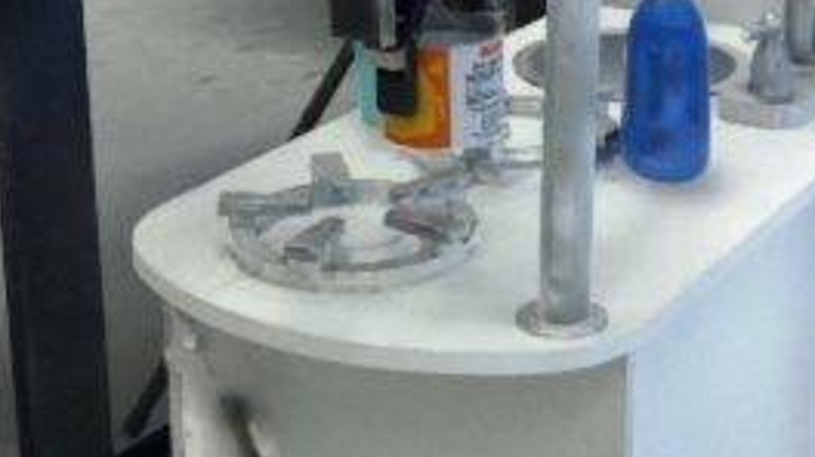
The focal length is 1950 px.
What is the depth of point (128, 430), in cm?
173.9
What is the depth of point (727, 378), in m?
1.071
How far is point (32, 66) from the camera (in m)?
1.315
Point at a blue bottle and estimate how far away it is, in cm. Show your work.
Location: (662, 94)
Edge pixels: (623, 89), (709, 89)
Apparent size = 709 - 623 = 86 px
True size ≈ 4.9 cm
Distance = focal length * true size / apparent size = 1950 * 4.9 / 86 = 111.1 cm
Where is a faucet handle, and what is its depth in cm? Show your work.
Location: (770, 81)
Edge pixels: (762, 19), (772, 98)
Apparent size = sqrt((772 - 762)^2 + (98 - 19)^2) = 80 px
True size ≈ 5.1 cm
Distance = focal length * true size / apparent size = 1950 * 5.1 / 80 = 124.3 cm
